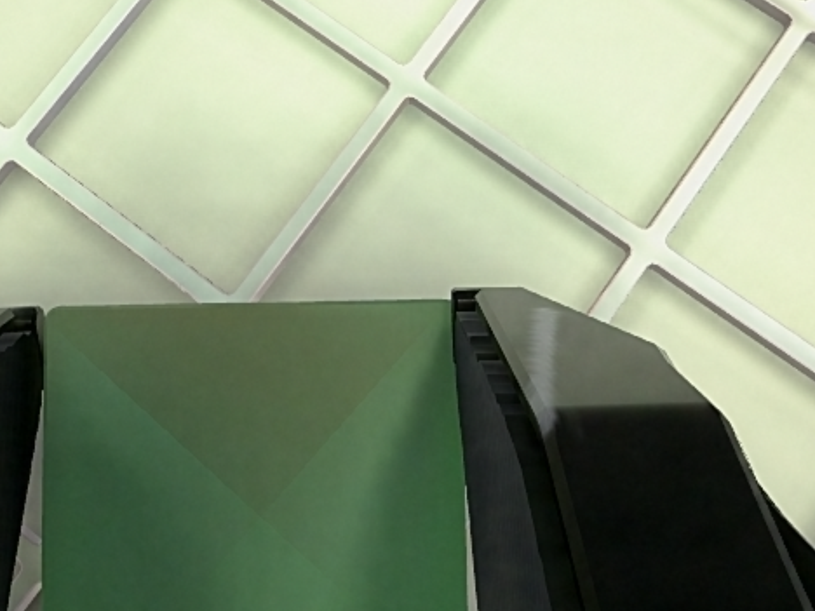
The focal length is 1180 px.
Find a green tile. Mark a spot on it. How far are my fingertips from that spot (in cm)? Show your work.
Where the fingertips would meet: at (260, 340), depth ≈ 7.9 cm
Green tile: at (269, 545), depth ≈ 7.4 cm
Ahead = object depth - fingertip depth = 7.4 - 7.9 = -0.5 cm
Right of the fingertips ≈ 0.1 cm
Down from the fingertips ≈ 1.2 cm
Straight-line distance = sqrt(ahead^2 + right^2 + down^2) = sqrt((-0.5)^2 + 0.1^2 + 1.2^2) = 1.3 cm
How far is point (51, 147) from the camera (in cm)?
12.7
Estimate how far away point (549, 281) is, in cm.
12.0
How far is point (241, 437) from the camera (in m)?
0.074
